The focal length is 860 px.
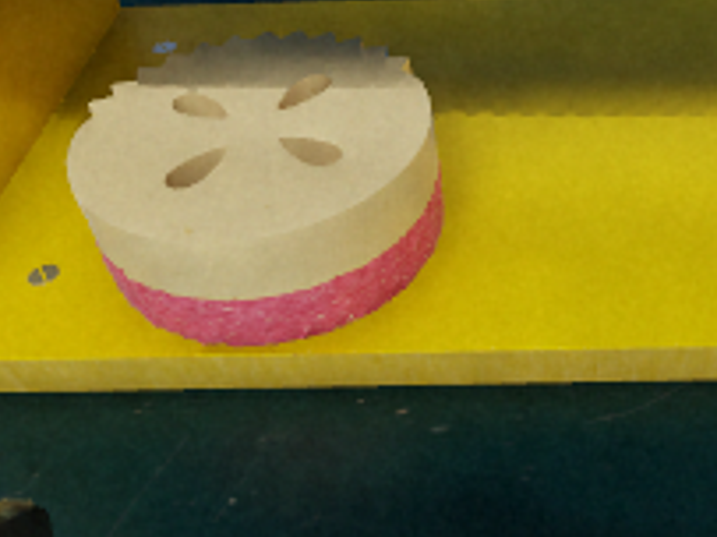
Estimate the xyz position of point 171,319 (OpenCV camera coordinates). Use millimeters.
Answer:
(-47, 14, 238)

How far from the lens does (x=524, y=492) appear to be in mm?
207

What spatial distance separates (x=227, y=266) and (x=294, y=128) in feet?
0.15

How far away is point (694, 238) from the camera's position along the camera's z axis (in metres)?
0.24

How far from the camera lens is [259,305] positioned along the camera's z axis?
0.736ft

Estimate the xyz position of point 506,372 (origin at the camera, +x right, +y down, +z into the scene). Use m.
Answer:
(0.041, 0.028, 0.228)

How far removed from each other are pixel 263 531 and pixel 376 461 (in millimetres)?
32

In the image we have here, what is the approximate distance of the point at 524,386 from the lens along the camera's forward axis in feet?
0.75

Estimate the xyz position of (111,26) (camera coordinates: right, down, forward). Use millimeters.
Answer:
(-98, -99, 379)

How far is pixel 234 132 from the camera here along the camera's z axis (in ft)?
0.80

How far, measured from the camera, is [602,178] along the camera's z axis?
0.871 feet

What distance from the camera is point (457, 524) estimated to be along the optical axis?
20.4 centimetres

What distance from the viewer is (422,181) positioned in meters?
0.23

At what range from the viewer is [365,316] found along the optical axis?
238 mm

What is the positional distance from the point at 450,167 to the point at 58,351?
0.13 m
